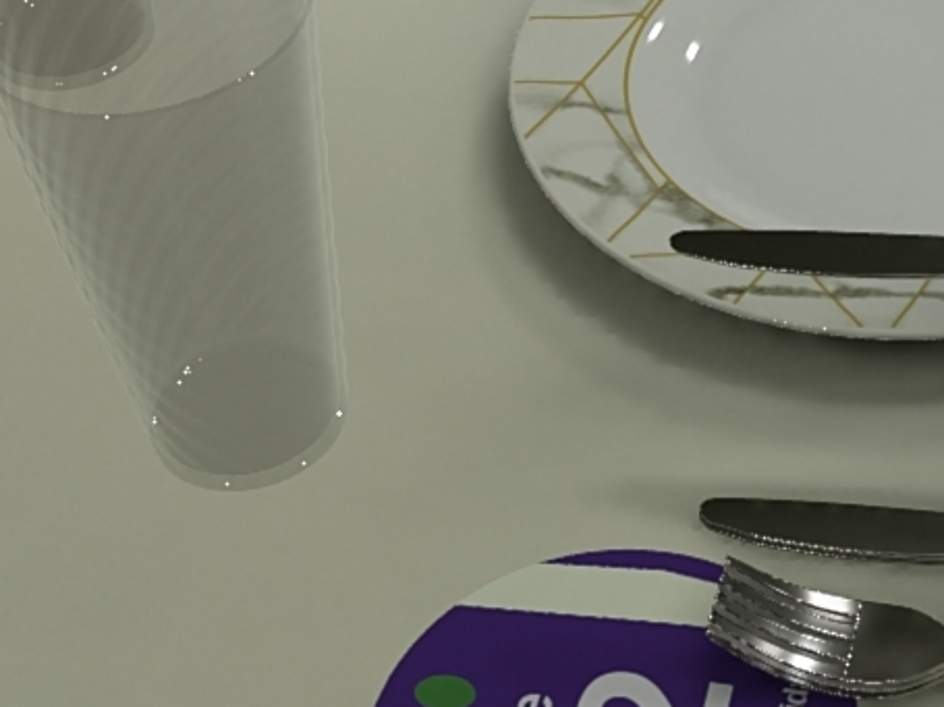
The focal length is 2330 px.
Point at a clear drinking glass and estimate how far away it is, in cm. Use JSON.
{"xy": [146, 164], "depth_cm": 55.4}
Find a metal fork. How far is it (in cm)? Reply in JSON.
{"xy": [872, 635], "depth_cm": 59.5}
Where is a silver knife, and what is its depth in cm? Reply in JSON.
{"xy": [851, 251], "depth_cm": 60.7}
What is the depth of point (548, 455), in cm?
65.7
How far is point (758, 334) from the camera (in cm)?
68.9
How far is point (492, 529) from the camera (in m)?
0.638
